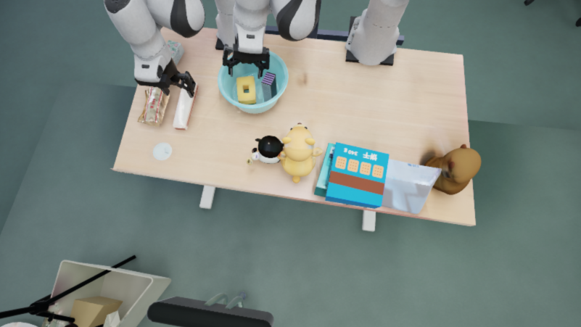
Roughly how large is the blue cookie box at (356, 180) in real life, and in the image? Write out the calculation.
Physical span ≈ 16.4 cm
Endpoints: (352, 205), (363, 148)
Span in pixels = √((363 − 352)² + (205 − 148)²) = 58 px
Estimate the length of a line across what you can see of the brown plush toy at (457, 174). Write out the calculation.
Physical span ≈ 11.6 cm
Endpoints: (448, 152), (463, 188)
Span in pixels = √((463 − 448)² + (188 − 152)²) = 39 px
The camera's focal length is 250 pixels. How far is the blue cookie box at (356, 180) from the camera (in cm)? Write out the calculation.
Distance from the camera = focal length × physical span ÷ span in pixels = 250 × 16.4 ÷ 58 = 70.7 cm
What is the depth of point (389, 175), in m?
0.712
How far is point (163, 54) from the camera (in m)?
0.684
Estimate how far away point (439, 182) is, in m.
0.749
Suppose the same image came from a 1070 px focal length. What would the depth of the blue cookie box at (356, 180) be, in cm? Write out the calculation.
Distance from the camera = focal length × physical span ÷ span in pixels = 1070 × 16.4 ÷ 58 = 302.6 cm
